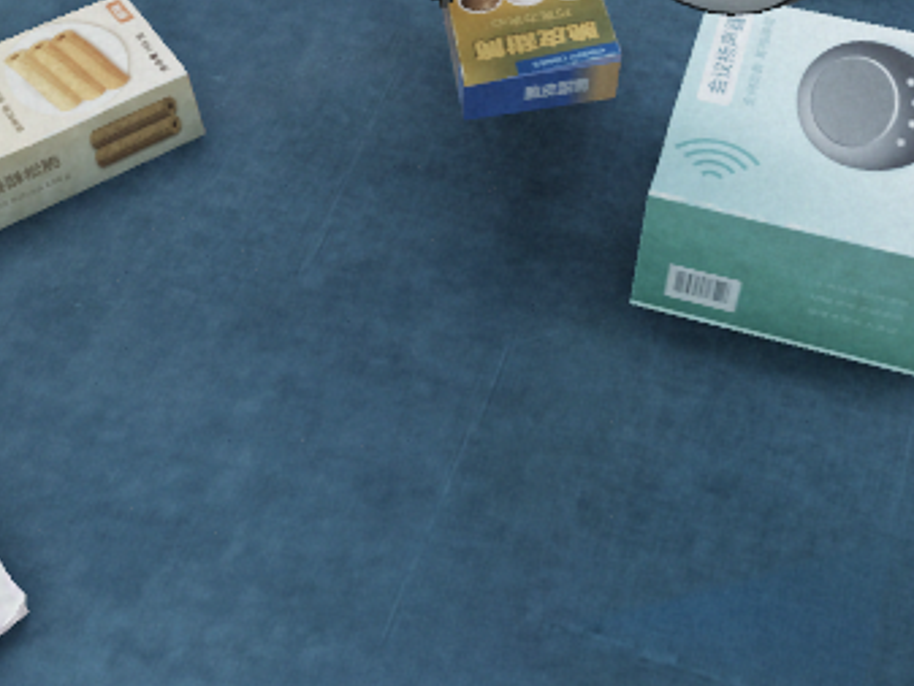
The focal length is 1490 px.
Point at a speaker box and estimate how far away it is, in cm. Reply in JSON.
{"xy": [877, 169], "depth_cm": 76.8}
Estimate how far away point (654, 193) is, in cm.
75.8
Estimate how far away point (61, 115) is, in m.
0.84
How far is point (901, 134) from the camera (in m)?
0.78
